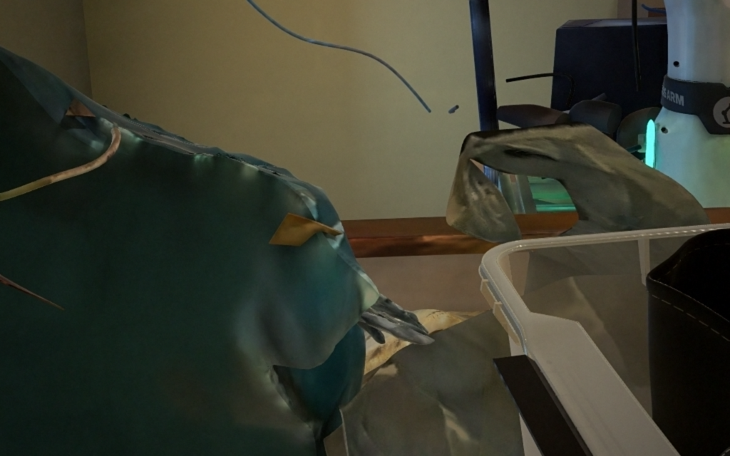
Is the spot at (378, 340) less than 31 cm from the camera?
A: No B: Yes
A
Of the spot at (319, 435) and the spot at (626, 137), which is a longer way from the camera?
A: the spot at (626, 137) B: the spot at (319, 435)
A
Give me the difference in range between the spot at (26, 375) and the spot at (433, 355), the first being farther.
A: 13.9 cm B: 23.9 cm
A
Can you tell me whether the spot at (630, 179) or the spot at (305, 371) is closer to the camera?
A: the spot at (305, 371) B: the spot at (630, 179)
B
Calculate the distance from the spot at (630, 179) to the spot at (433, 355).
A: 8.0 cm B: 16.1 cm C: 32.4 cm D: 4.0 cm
B
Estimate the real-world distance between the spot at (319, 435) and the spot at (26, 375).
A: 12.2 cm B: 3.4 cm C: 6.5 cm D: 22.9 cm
D
